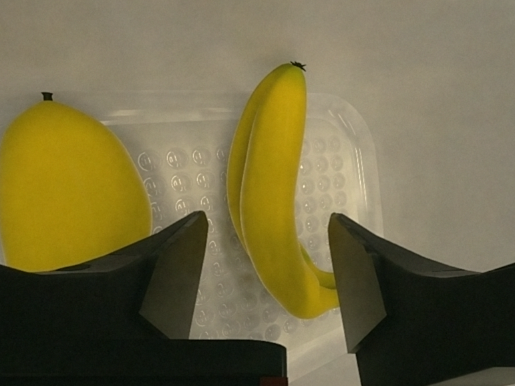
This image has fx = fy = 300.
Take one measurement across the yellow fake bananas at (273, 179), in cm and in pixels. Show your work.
Real size ≈ 14.4 cm
Edges: (260, 82), (292, 315)
Size in pixels = √((292 − 260)² + (315 − 82)²) = 235 px
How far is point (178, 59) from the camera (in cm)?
15.5
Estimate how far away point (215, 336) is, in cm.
23.0
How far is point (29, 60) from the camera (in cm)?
13.1
